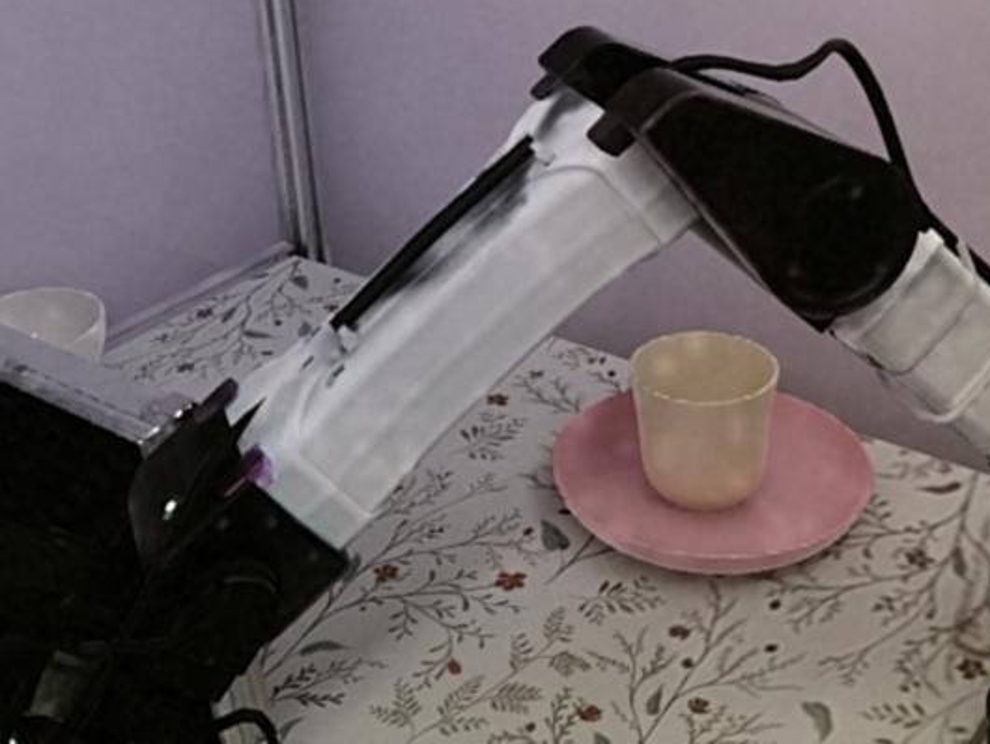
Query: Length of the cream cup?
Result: 11.4 cm
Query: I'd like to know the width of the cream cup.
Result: 7.8 cm
